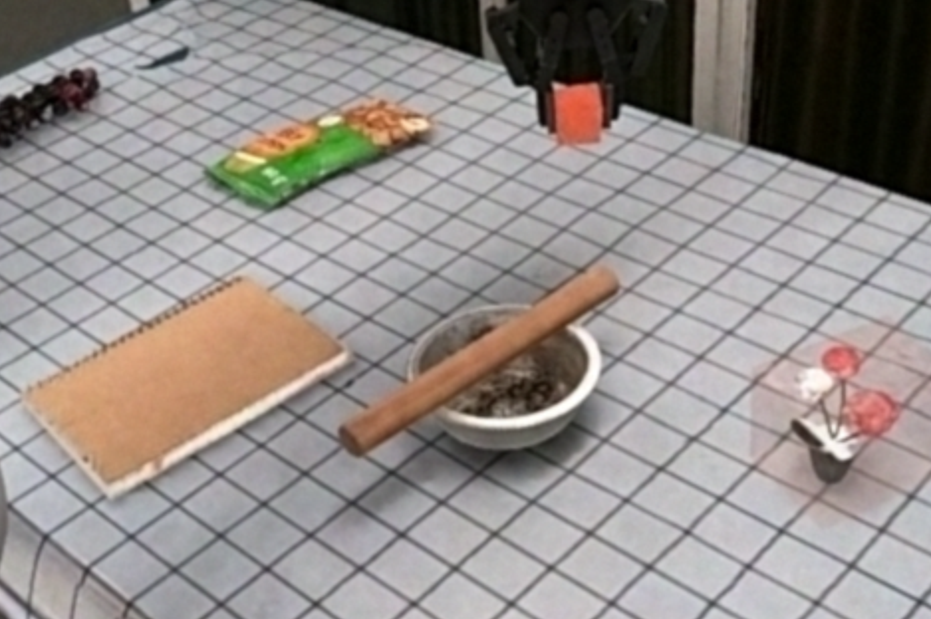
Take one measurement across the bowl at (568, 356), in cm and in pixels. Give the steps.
Actual size: about 11.5 cm
Edges: (463, 442), (599, 355)
Apparent size = sqrt((599 - 463)^2 + (442 - 355)^2) = 161 px
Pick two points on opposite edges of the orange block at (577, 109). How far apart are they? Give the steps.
Actual size: about 4.9 cm
Edges: (577, 85), (579, 144)
Apparent size = sqrt((579 - 577)^2 + (144 - 85)^2) = 59 px
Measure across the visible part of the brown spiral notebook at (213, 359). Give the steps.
Actual size: about 21.5 cm
Edges: (63, 446), (297, 311)
Apparent size = sqrt((297 - 63)^2 + (446 - 311)^2) = 270 px
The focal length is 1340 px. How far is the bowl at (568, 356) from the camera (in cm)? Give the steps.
Distance from the camera = focal length * actual size / apparent size = 1340 * 11.5 / 161 = 95.7 cm
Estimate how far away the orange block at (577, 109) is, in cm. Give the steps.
Distance from the camera = focal length * actual size / apparent size = 1340 * 4.9 / 59 = 111.3 cm
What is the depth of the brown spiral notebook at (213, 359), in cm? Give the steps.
Distance from the camera = focal length * actual size / apparent size = 1340 * 21.5 / 270 = 106.7 cm
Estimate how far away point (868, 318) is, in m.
1.04
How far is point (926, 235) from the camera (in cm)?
111.8
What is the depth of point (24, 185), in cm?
131.6
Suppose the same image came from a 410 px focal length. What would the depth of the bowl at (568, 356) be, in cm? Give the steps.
Distance from the camera = focal length * actual size / apparent size = 410 * 11.5 / 161 = 29.3 cm
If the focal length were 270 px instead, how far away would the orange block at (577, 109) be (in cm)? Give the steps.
Distance from the camera = focal length * actual size / apparent size = 270 * 4.9 / 59 = 22.4 cm
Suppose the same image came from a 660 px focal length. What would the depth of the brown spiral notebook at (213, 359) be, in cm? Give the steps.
Distance from the camera = focal length * actual size / apparent size = 660 * 21.5 / 270 = 52.6 cm
